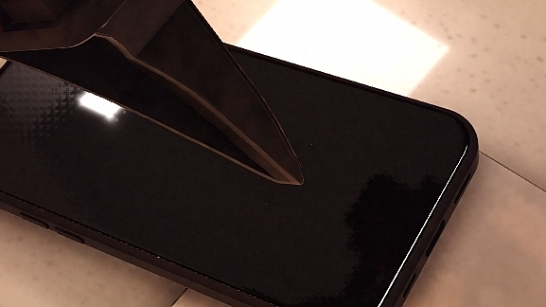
| the point at (462, 9) ↔ the point at (6, 0) distance (mm) | 235 |
| camera depth of the point at (6, 0) (mm) | 197 |
| lens-to-point at (276, 288) distance (mm) | 307 |
| viewer distance to the point at (47, 234) (mm) | 363 |
| the point at (396, 185) distance from viewpoint (mm) | 320 |
| the point at (462, 9)-the point at (404, 244) closer to camera | point at (404, 244) |
| the point at (170, 292) depth value (mm) | 350 |
